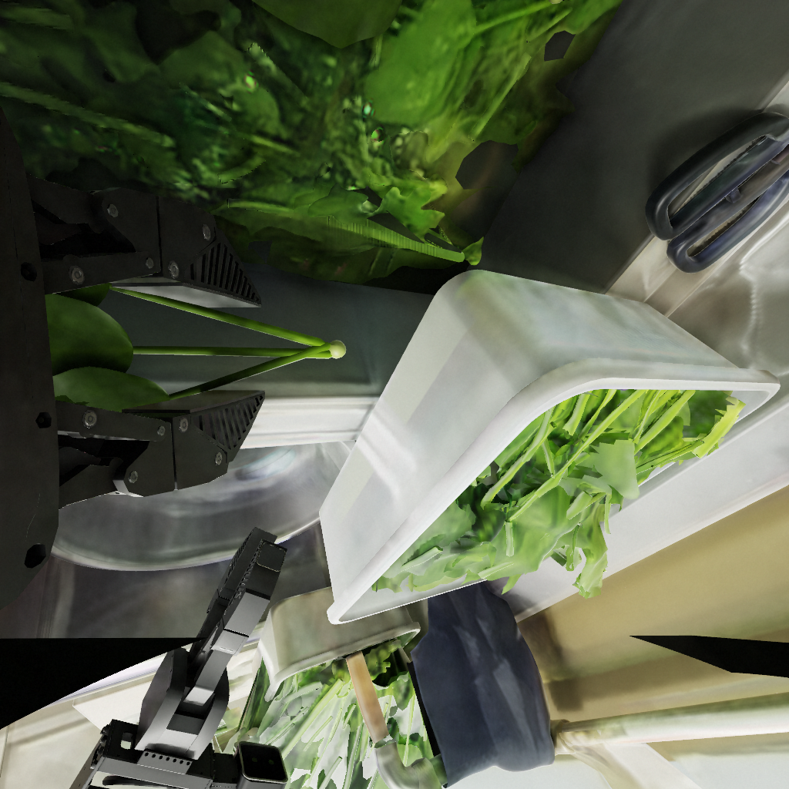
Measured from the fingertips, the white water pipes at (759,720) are forty-one centimetres away.
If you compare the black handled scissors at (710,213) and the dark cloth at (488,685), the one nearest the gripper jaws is the black handled scissors.
